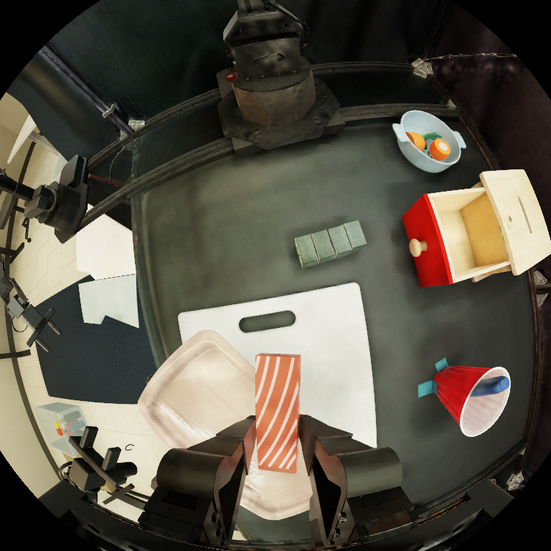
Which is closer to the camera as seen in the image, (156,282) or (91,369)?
(156,282)

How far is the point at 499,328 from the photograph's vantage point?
260mm

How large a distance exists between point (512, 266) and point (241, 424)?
0.35 meters

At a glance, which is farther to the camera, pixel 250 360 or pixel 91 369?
pixel 91 369

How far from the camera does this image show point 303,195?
0.33 m

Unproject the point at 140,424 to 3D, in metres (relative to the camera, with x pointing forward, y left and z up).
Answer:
(1.093, 0.908, -1.005)

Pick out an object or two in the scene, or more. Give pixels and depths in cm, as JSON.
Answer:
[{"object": "salmon sushi", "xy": [283, 385], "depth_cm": 11.0}, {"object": "red container", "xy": [451, 387], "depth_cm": 21.3}, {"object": "wooden box", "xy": [509, 205], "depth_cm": 17.9}, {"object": "blue utensil", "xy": [498, 387], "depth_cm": 12.6}]

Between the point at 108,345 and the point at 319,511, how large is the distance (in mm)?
1630

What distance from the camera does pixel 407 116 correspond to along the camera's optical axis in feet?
0.92

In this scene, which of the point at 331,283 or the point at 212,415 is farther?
the point at 331,283

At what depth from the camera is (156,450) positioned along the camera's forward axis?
1.06 m

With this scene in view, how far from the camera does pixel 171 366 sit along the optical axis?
0.597 ft

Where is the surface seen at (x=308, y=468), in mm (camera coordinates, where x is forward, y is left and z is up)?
(83, -17, -97)

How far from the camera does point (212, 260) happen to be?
0.33 m

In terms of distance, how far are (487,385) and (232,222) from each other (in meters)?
0.41

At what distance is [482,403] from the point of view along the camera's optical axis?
18.9 centimetres

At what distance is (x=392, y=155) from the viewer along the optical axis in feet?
1.04

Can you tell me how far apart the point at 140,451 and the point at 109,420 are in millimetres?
341
